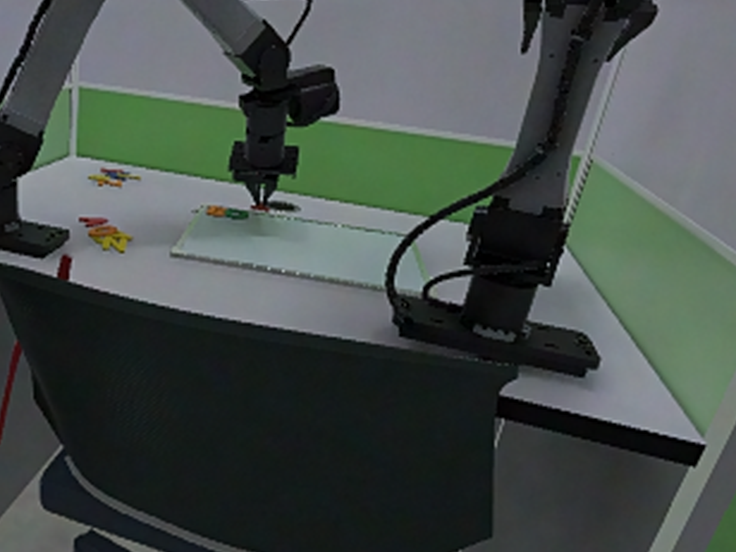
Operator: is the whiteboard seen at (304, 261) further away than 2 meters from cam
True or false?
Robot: False
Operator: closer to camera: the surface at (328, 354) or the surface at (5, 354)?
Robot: The surface at (328, 354)
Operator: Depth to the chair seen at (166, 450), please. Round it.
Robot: 0.66 meters
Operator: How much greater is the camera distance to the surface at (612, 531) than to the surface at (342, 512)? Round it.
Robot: 0.13 meters
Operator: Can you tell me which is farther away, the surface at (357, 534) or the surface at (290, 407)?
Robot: The surface at (357, 534)
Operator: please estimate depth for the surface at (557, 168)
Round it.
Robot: 0.68 meters
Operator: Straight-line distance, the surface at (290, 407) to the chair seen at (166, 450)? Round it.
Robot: 0.16 meters
